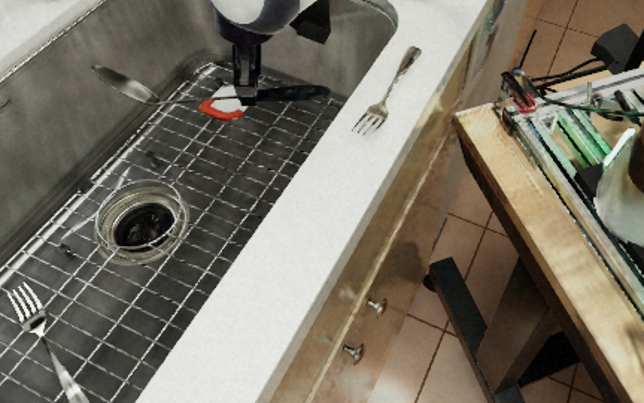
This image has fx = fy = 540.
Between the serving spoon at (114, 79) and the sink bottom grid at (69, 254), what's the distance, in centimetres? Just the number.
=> 25.6
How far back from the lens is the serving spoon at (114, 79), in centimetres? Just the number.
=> 79.9
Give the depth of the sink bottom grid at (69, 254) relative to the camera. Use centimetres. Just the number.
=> 82.3
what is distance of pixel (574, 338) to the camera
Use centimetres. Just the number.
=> 72.0
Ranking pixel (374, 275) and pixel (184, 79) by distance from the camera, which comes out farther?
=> pixel (184, 79)
